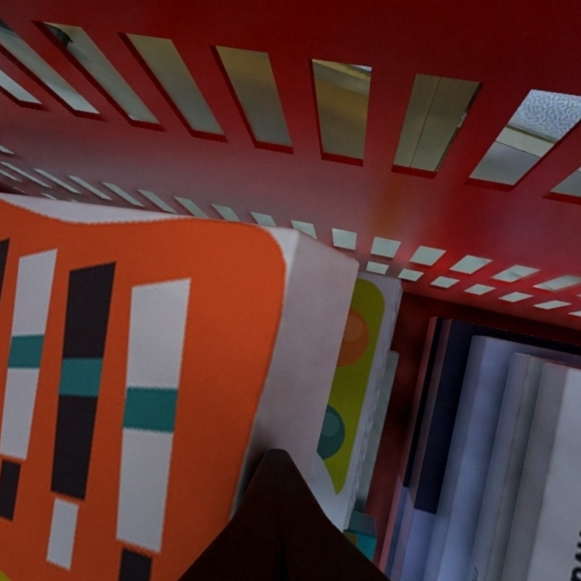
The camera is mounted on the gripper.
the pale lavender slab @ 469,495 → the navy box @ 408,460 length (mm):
52
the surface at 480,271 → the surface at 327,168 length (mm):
96
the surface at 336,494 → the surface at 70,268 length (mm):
144
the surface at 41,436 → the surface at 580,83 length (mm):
150
